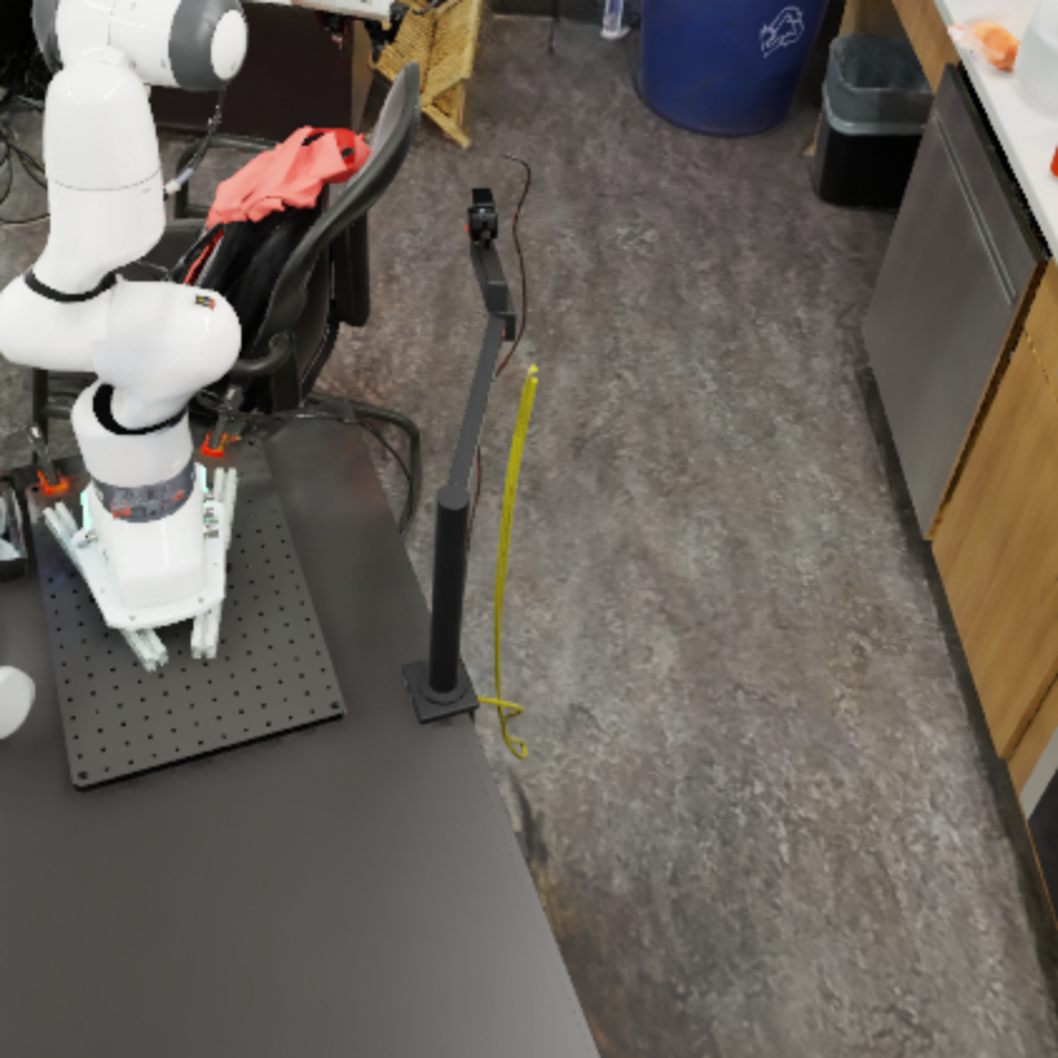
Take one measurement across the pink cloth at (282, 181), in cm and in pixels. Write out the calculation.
Real size ≈ 26.6 cm
Edge pixels: (208, 228), (356, 135)
Apparent size = √((356 - 208)² + (228 - 135)²) = 175 px
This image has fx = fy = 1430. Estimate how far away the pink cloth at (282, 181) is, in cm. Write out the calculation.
Distance from the camera = focal length · real size / apparent size = 1430 · 26.6 / 175 = 217.4 cm
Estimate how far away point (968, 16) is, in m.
2.746
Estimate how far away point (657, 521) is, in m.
2.890
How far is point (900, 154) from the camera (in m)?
3.609
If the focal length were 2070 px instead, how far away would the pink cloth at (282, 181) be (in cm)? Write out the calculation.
Distance from the camera = focal length · real size / apparent size = 2070 · 26.6 / 175 = 314.6 cm
